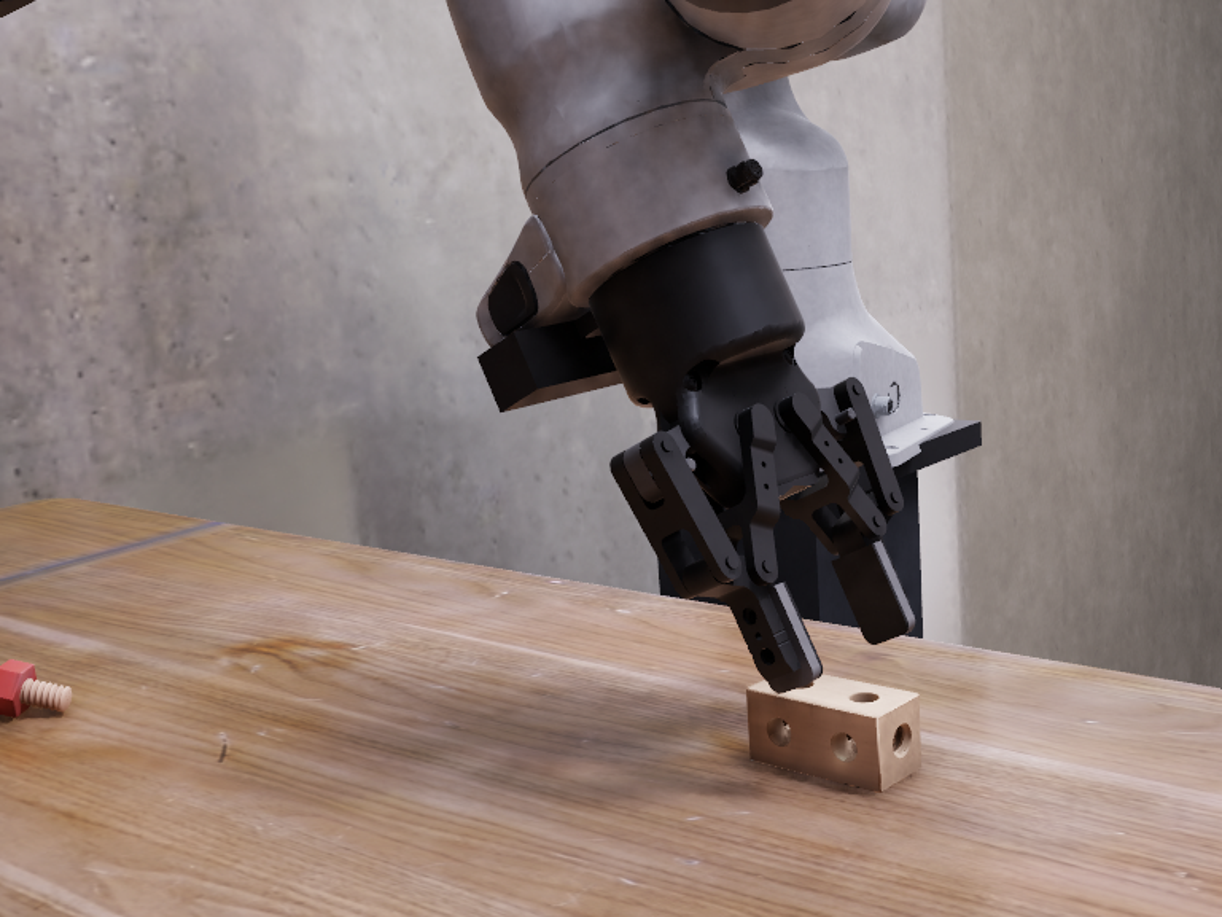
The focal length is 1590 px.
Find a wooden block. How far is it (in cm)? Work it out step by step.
Position in the image: (869, 742)
Endpoints: (747, 712), (921, 747)
Size in the image = sqrt((921 - 747)^2 + (747 - 712)^2) = 177 px
Real size ≈ 6.8 cm
Depth = focal length * real size / size in the image = 1590 * 6.8 / 177 = 61.1 cm
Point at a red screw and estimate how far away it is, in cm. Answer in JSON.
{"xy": [15, 693], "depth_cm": 73.4}
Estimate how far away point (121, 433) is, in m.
1.31
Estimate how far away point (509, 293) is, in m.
0.65
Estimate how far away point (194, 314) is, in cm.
135.5
